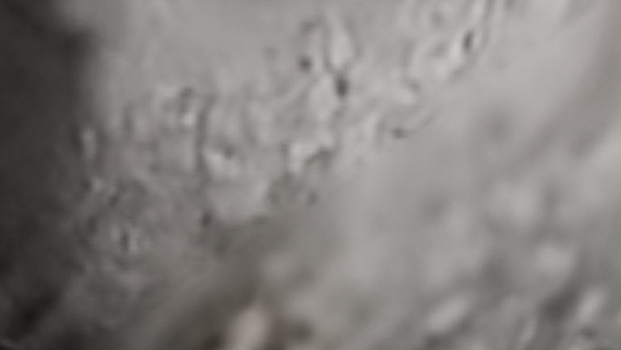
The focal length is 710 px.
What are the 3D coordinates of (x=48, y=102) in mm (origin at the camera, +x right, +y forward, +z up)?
(-26, 69, 7)

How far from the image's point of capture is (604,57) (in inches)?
2.74

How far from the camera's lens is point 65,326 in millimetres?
83

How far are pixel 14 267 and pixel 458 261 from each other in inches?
1.94

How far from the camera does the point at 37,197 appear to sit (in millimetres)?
74

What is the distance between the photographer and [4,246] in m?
0.077

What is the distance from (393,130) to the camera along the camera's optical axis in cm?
7.2

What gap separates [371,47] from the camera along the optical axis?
0.068 m

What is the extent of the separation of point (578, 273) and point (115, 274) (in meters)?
0.053

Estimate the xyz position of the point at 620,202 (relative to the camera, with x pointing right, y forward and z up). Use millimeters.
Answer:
(34, 78, -3)

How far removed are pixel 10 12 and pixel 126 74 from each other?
0.038 ft

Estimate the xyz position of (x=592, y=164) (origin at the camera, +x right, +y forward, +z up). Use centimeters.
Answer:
(3.0, 7.5, 0.1)

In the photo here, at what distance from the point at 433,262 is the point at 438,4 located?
2.9cm

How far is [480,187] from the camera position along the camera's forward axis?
76mm

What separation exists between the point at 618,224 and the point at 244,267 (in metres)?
0.042

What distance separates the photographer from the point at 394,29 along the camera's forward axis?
0.067 meters

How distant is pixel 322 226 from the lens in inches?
3.05
